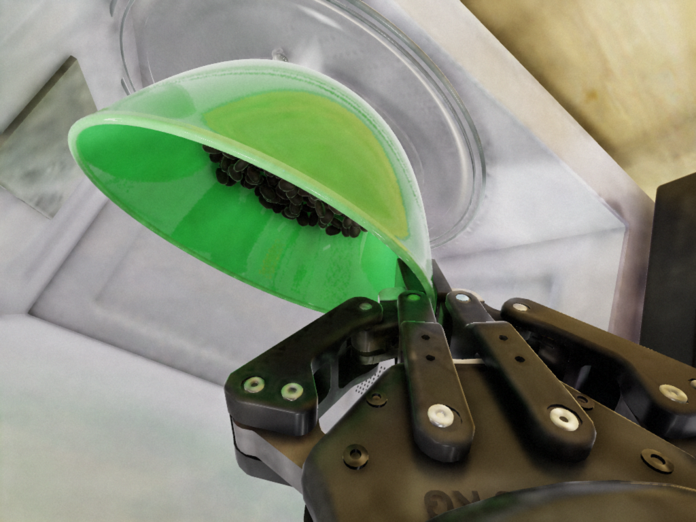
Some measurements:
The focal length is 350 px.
<question>Is distance camera to the point at column 203, row 236 smaller than 0.4 m?
A. No B. Yes</question>
<answer>B</answer>
<question>What is the depth value of the point at column 543, row 469?
A. 0.035 m B. 0.069 m</question>
<answer>B</answer>
<question>Depth reading at the point at column 556, row 371?
A. 0.070 m B. 0.119 m</question>
<answer>B</answer>
<question>In terms of distance from the camera, by what margin does the point at column 9, row 379 exceed the point at column 65, row 429?
A. 0.024 m B. 0.111 m C. 0.052 m</question>
<answer>A</answer>
<question>What depth would a depth sensor at the camera report for the point at column 124, row 204?
A. 0.765 m B. 0.363 m C. 0.173 m D. 1.609 m</question>
<answer>C</answer>
<question>Estimate how far from the lens the point at column 151, row 278 is.
A. 0.527 m B. 0.762 m C. 0.364 m</question>
<answer>C</answer>
<question>How much distance lies between the point at column 203, row 236 and the point at column 556, row 371, point to point?
A. 0.193 m B. 0.094 m</question>
<answer>A</answer>
